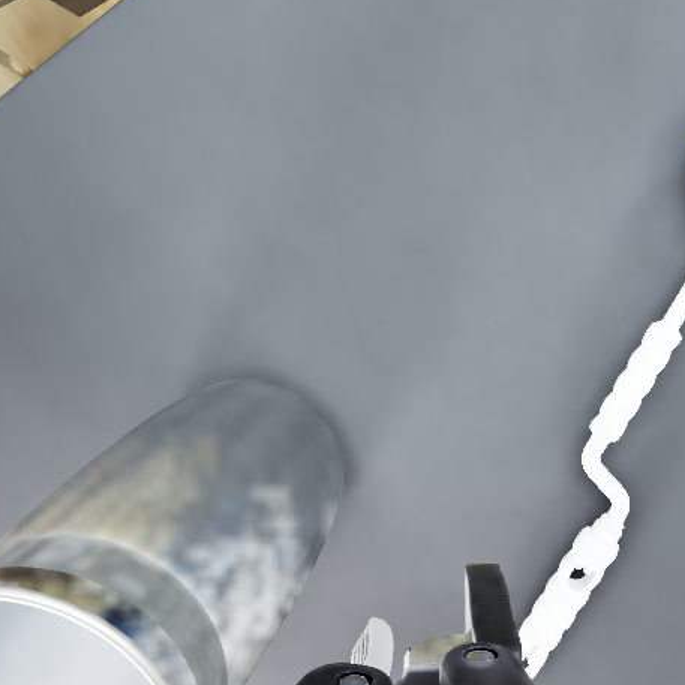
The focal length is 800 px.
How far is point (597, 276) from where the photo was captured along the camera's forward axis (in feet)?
1.218

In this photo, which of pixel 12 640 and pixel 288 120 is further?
pixel 288 120

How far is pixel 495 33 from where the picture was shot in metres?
0.365

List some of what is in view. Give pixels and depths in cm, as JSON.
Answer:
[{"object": "silver flask", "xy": [194, 534], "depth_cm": 22.9}]

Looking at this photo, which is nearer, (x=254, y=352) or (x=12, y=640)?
(x=12, y=640)

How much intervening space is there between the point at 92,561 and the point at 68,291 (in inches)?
9.11

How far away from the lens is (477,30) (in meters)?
0.366

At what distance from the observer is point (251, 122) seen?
1.263 ft

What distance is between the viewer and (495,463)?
0.389 meters

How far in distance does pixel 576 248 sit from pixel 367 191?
0.099 meters

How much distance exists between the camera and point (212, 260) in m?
0.395

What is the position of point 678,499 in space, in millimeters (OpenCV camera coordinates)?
(170, 79, 379)

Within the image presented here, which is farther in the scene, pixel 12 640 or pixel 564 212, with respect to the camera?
pixel 564 212

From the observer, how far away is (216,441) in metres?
0.290

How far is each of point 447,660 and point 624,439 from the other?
0.293 meters

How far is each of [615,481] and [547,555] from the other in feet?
0.184

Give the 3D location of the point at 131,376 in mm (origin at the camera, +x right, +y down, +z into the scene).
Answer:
(-100, 19, 408)

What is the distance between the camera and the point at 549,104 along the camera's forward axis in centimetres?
36.5
